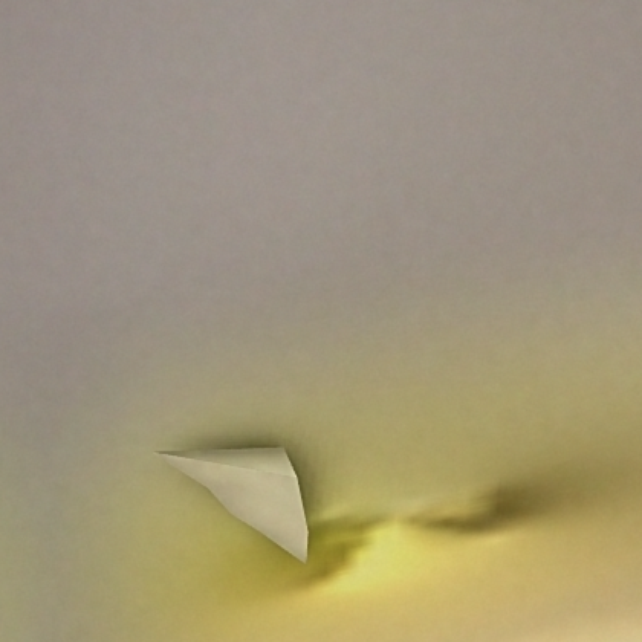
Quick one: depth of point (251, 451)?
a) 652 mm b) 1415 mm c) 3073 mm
a
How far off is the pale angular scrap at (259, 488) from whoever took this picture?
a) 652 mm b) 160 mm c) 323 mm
a
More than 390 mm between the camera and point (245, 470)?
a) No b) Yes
b
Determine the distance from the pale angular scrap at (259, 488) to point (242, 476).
6 mm
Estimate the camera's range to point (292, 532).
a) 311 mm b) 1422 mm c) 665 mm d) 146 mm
c
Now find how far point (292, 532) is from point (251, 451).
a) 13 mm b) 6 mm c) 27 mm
c
